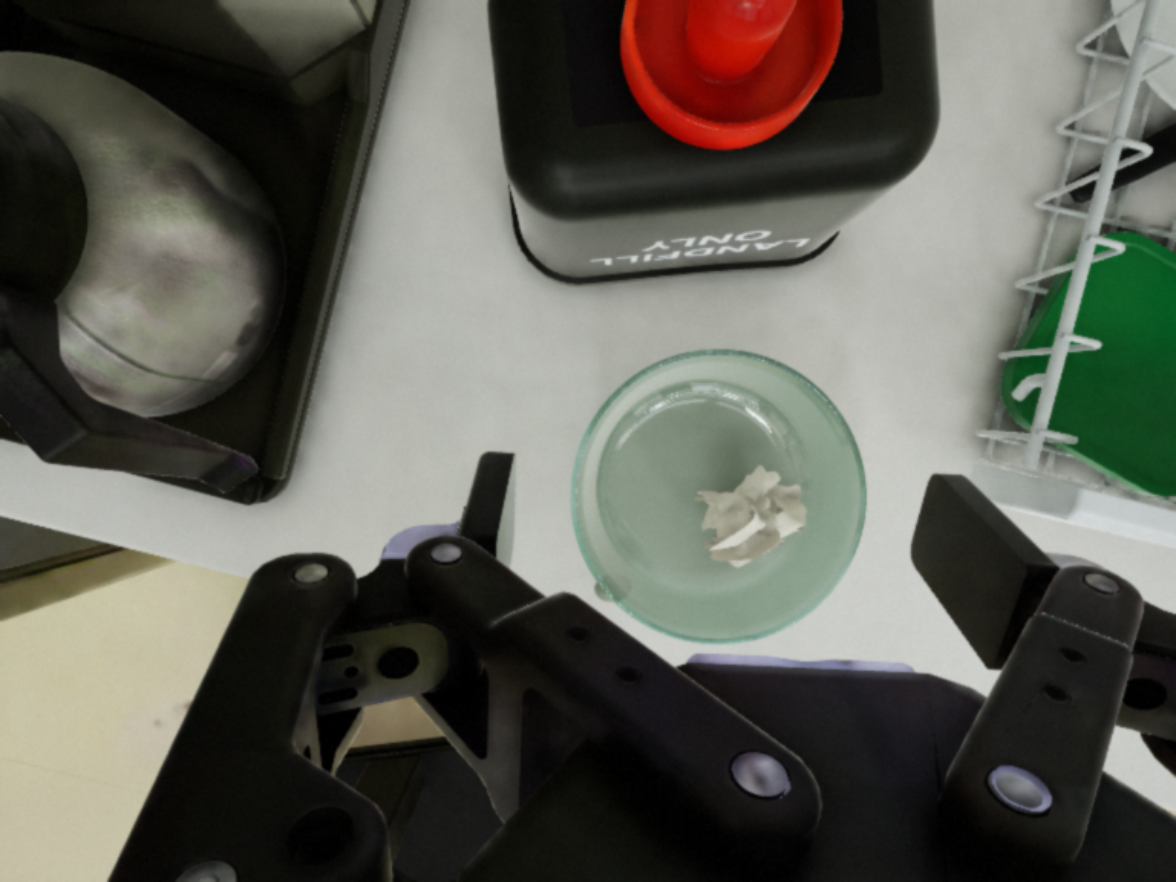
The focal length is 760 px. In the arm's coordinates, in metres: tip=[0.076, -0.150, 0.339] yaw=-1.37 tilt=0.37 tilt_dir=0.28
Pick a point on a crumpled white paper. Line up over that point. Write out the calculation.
Crumpled white paper: pixel (764, 522)
Where the gripper would land: (636, 432)
Error right in the picture ≈ 0.065 m
Error up in the picture ≈ -0.042 m
Picture right, in the arm's axes = (cos(yaw), sin(yaw)) = (cos(-1.37), sin(-1.37)) = (0.199, -0.980)
Picture up, in the arm's axes = (-sin(yaw), cos(yaw)) = (0.980, 0.199)
Move = error right × picture right + error up × picture up = 0.065 × (0.199, -0.980) + (-0.042) × (0.980, 0.199) = (-0.028, -0.072) m
New position = tip + move = (0.076, -0.150) + (-0.028, -0.072) = (0.048, -0.222) m
Distance to move = √((-0.028)² + (-0.072)²) = 0.077 m
Lined up already (within 0.02 m)? 0.077 ≥ 0.02, so no
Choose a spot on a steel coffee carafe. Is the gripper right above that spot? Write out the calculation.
Steel coffee carafe: pixel (181, 261)
Where the gripper would land: (636, 432)
Error right in the picture ≈ -0.209 m
Error up in the picture ≈ 0.068 m
Picture right, in the arm's axes = (cos(yaw), sin(yaw)) = (cos(-1.37), sin(-1.37)) = (0.199, -0.980)
Picture up, in the arm's axes = (-sin(yaw), cos(yaw)) = (0.980, 0.199)
Move = error right × picture right + error up × picture up = -0.209 × (0.199, -0.980) + 0.068 × (0.980, 0.199) = (0.025, 0.218) m
New position = tip + move = (0.076, -0.150) + (0.025, 0.218) = (0.101, 0.068) m
Distance to move = √(0.025² + 0.218²) = 0.219 m
Lined up (within 0.02 m)? 0.219 ≥ 0.02, so no
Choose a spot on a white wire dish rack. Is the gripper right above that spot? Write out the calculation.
White wire dish rack: pixel (1115, 513)
Where the gripper would land: (636, 432)
Error right in the picture ≈ 0.192 m
Error up in the picture ≈ -0.020 m
Picture right, in the arm's axes = (cos(yaw), sin(yaw)) = (cos(-1.37), sin(-1.37)) = (0.199, -0.980)
Picture up, in the arm's axes = (-sin(yaw), cos(yaw)) = (0.980, 0.199)
Move = error right × picture right + error up × picture up = 0.192 × (0.199, -0.980) + (-0.020) × (0.980, 0.199) = (0.019, -0.192) m
New position = tip + move = (0.076, -0.150) + (0.019, -0.192) = (0.095, -0.342) m
Distance to move = √(0.019² + (-0.192)²) = 0.193 m
Lined up (within 0.02 m)? 0.193 ≥ 0.02, so no
